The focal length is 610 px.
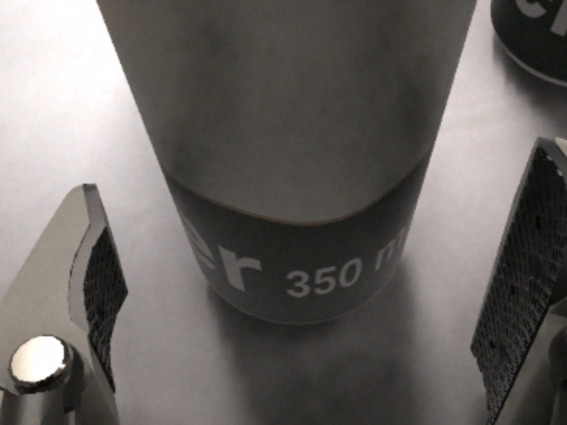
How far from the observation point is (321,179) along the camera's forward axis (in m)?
0.091

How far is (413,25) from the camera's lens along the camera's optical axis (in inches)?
2.71

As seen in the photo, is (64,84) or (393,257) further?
(64,84)

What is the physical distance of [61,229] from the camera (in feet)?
0.360

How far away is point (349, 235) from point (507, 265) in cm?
2.9

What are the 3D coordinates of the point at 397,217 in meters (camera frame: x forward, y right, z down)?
(0.117, 0.022, 0.001)

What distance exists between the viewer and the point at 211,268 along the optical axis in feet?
0.452

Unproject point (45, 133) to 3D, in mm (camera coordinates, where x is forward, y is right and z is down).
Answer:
(190, -75, -25)

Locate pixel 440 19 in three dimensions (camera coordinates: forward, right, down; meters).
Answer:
(0.072, 0.019, -0.023)

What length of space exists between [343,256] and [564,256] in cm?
4.4

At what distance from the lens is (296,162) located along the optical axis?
8.6cm

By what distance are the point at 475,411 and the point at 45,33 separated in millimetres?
183

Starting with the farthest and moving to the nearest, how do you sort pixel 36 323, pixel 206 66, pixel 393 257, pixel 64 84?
pixel 64 84, pixel 393 257, pixel 36 323, pixel 206 66

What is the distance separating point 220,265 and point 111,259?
0.024 meters

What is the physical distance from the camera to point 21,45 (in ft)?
0.686

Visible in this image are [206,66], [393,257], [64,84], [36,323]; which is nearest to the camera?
[206,66]

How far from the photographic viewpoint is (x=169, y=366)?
153mm

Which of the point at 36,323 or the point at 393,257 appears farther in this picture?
the point at 393,257

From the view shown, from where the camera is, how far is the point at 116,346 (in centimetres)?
15.6

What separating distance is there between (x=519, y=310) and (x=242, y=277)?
0.179 feet

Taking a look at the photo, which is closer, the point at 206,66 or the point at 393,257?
the point at 206,66

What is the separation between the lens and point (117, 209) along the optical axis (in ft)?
0.575

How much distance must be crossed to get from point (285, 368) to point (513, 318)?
60 mm
